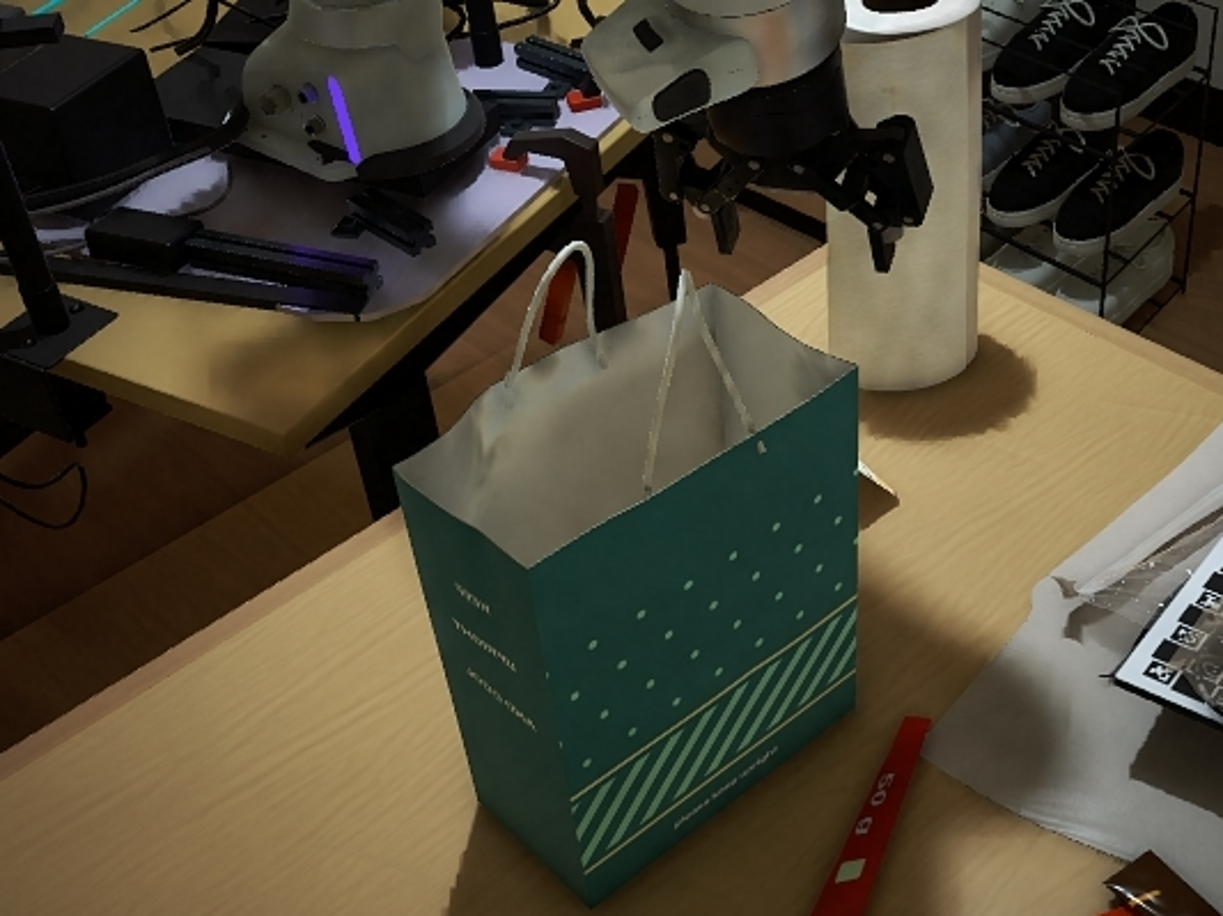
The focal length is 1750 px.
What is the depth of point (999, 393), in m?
1.288
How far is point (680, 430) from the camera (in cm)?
99.7
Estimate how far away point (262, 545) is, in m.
2.395
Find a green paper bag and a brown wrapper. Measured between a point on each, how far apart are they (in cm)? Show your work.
Green paper bag: pixel (678, 519), depth ≈ 85.0 cm
Brown wrapper: pixel (1143, 882), depth ≈ 93.9 cm
Offset across the image ≈ 31.9 cm
Depth offset = 93.9 - 85.0 = 8.9 cm
Total distance = sqrt(offset across the image^2 + depth offset^2) = sqrt(31.9^2 + 8.9^2) = 33.1 cm
